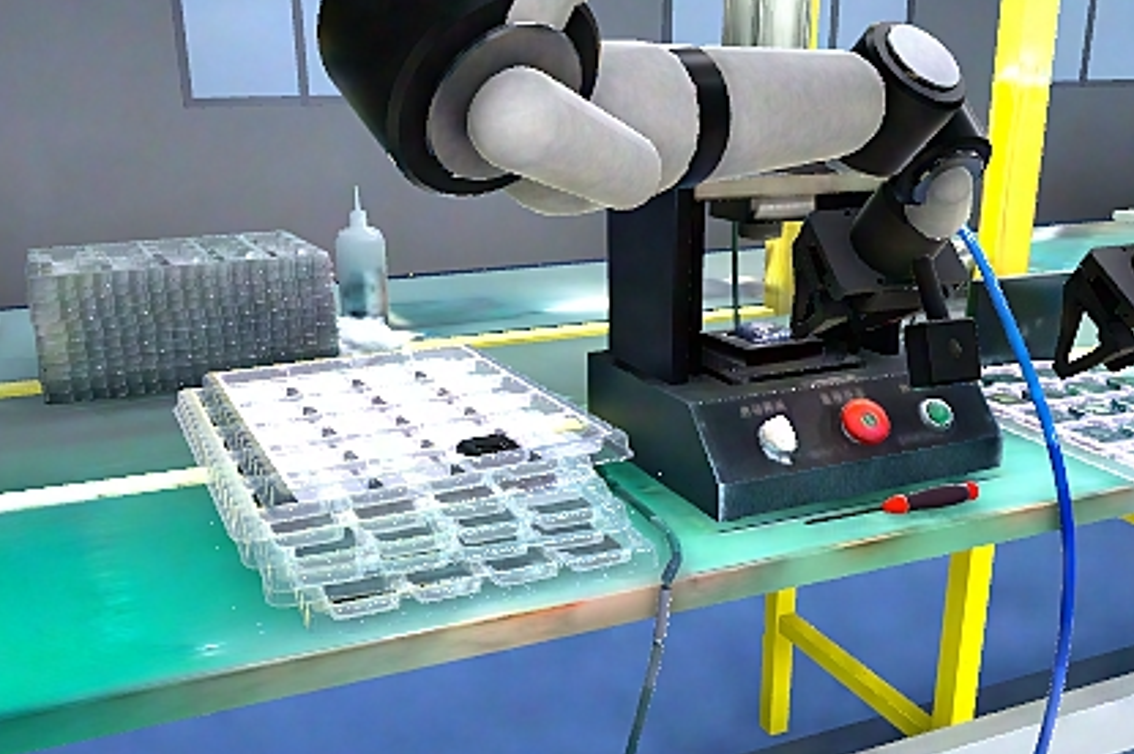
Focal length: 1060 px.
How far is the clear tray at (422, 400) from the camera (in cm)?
77.8
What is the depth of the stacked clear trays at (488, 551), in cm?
70.4
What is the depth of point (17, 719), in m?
0.580
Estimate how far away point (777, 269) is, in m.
1.555
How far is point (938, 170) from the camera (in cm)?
59.4
